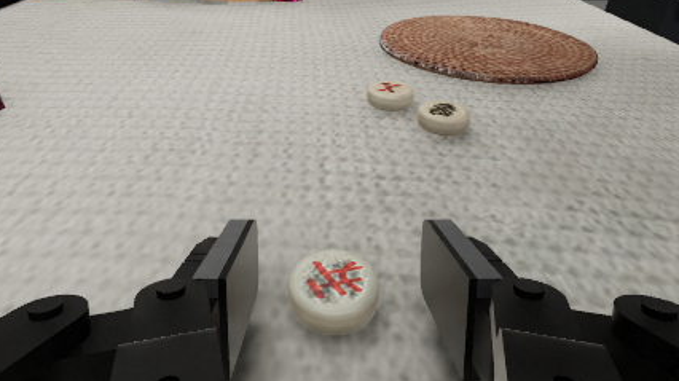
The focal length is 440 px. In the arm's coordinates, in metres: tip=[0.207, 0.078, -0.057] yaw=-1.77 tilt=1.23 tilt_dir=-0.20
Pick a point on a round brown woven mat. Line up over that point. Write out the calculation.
Round brown woven mat: pixel (486, 54)
Where the gripper would land: (339, 286)
Offset right in the picture ≈ 0.111 m
Offset up in the picture ≈ 0.214 m
Picture right, in the arm's axes = (cos(yaw), sin(yaw)) = (cos(-1.77), sin(-1.77)) = (-0.198, -0.980)
Picture up, in the arm's axes = (-sin(yaw), cos(yaw)) = (0.980, -0.198)
Move = offset right × picture right + offset up × picture up = 0.111 × (-0.198, -0.980) + 0.214 × (0.980, -0.198) = (0.188, -0.151) m
Target = tip + move = (0.207, 0.078) + (0.188, -0.151) = (0.395, -0.073) m
Distance to move = √(0.188² + (-0.151)²) = 0.241 m
Lined up before moving (within 0.02 m)? 0.241 ≥ 0.02, so no
